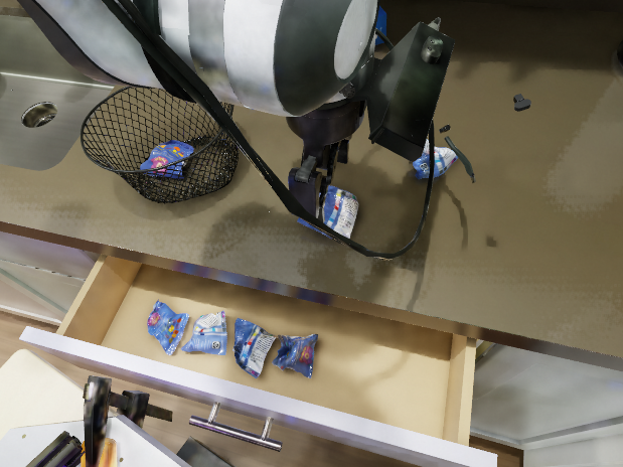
How far into the scene is the cabinet door at [45, 285], counting from the camera?
[A] 942 mm
[B] 589 mm
A
The blue white sachet at [260, 343]: more than 400 mm from the lens or not?
[A] Yes
[B] No
A
Do you think the spot at pixel [208, 105] or the black basket at [121, 172] is closer to the camera?
[A] the spot at pixel [208, 105]
[B] the black basket at [121, 172]
A
closer to camera: the spot at pixel [44, 412] or the spot at pixel [260, 87]?
[A] the spot at pixel [44, 412]
[B] the spot at pixel [260, 87]
B
